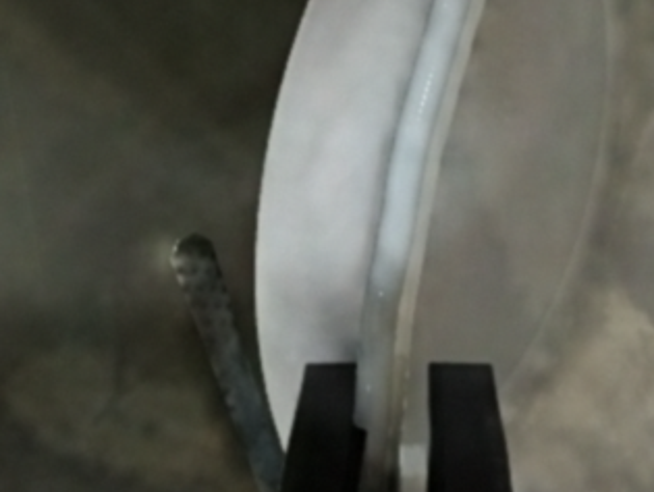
From the camera's viewpoint, is point 61,129 closer in than point 310,243? Answer yes or no. no
From the camera's viewpoint, is point 57,258 closer in than point 468,266? Answer yes or no. no
From the camera's viewpoint, is point 528,84 closer in than point 144,40? Answer yes or no. yes
Range to point 146,44? 0.427 meters
What's the spatial distance between point 144,40 and point 57,258? 0.065 meters
Estimate the real-world distance between point 528,84 and point 310,243. 0.085 meters
